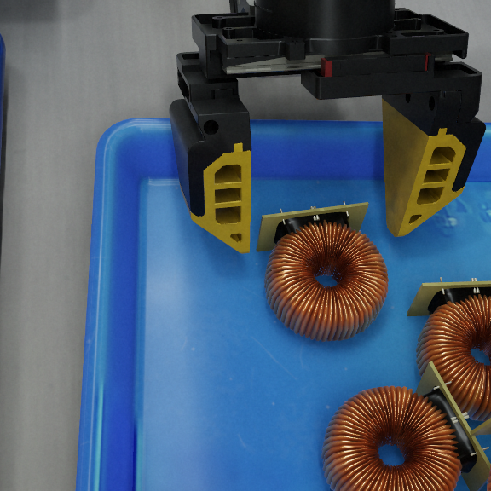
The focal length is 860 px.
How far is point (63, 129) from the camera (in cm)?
44.2
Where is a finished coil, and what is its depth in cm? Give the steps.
Position in the image: (294, 305)
Edges: (310, 207), (339, 340)
Apparent span = √((339 - 310)² + (340 - 207)²) = 136 px
Actual span ≈ 6.1 cm
Distance = focal length · actual span / apparent span = 860 · 6.1 / 136 = 38.6 cm
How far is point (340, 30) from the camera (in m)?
0.329
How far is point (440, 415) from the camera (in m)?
0.343
